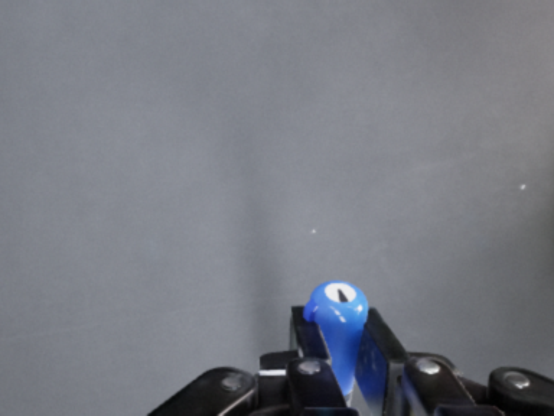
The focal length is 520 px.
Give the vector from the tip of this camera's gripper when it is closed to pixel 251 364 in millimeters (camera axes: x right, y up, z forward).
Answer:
(-32, -49, 129)

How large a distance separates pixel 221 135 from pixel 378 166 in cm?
9.0

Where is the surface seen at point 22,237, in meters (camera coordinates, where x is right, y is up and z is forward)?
(-0.142, -0.016, 0.282)

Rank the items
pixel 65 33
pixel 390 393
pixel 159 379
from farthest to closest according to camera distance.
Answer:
1. pixel 159 379
2. pixel 65 33
3. pixel 390 393

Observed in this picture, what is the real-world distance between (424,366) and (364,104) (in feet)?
0.627

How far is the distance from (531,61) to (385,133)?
0.089m

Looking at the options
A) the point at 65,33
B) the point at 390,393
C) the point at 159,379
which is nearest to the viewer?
the point at 390,393

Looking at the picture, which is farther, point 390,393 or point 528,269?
point 528,269

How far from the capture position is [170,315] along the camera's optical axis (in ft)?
0.960

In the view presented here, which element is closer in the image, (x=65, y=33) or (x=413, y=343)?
(x=65, y=33)

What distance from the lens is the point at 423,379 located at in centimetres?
12.0

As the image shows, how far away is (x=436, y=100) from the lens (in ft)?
0.961

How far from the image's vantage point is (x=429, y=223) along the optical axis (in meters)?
0.299

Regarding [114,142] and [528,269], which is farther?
[528,269]

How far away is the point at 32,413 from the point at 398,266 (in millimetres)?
227

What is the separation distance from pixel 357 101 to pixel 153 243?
138 millimetres

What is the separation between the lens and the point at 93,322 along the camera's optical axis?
0.950 ft

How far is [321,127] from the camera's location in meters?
0.289

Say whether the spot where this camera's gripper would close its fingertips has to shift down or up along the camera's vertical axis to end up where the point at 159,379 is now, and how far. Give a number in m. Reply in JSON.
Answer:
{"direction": "down", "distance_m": 0.058}

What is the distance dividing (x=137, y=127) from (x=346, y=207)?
12.4 cm

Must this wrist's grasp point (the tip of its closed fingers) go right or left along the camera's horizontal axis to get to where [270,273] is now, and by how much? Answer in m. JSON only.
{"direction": "left", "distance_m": 0.021}

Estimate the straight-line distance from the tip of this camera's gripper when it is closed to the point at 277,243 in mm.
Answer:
127

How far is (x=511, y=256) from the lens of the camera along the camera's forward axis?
11.99 inches

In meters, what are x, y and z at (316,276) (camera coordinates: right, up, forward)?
(0.022, -0.039, 0.297)

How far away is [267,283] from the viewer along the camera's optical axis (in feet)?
0.969

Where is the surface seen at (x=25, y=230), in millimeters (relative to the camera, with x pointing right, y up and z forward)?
(-140, -12, 282)

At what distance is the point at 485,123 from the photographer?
296mm
